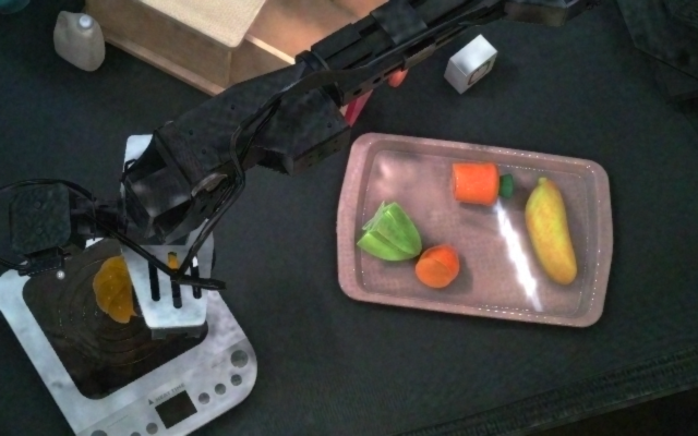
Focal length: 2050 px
the white rectangular block near 462,77 distance to camera - 1.71 metres
the toy milk jug near 86,39–the green toy food near 382,234 distance - 0.29 metres
the green toy food near 382,234 z distance from camera - 1.63 metres
